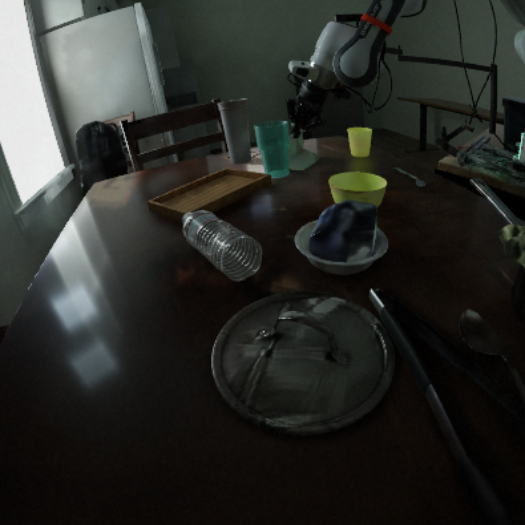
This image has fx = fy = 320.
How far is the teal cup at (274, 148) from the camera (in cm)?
80.0
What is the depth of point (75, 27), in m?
1.616
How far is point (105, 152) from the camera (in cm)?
179.5
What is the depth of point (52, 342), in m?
0.389
